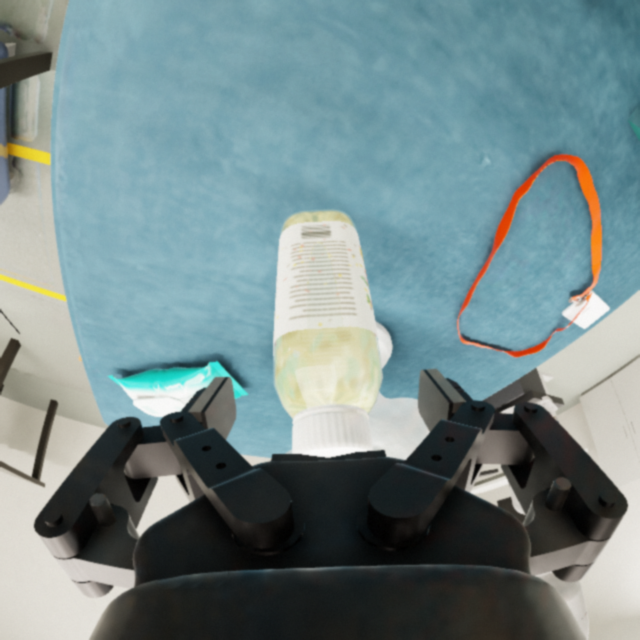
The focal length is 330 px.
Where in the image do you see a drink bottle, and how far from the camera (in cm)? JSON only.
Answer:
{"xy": [305, 351], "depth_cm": 16.1}

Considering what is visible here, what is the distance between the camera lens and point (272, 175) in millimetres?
217

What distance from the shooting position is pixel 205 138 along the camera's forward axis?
18.8 cm

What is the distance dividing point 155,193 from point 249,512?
0.241 m

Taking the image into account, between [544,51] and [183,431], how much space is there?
293 mm

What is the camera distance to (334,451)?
14.6 centimetres

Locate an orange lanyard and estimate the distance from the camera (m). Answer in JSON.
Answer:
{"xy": [583, 178], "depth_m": 0.201}

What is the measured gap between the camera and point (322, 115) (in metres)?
0.182

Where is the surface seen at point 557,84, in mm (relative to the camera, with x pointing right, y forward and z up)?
(171, 147, 169)

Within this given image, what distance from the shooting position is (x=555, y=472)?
0.062m

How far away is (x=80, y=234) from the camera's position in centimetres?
23.6

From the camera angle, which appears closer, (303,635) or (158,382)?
(303,635)

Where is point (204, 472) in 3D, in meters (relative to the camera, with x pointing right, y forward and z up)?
(-0.026, 0.065, -0.035)

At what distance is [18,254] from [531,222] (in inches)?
70.33

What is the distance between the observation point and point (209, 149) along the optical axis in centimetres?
19.5

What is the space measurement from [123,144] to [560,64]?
317 mm

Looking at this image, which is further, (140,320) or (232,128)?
(140,320)

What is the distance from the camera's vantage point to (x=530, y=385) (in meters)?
0.623
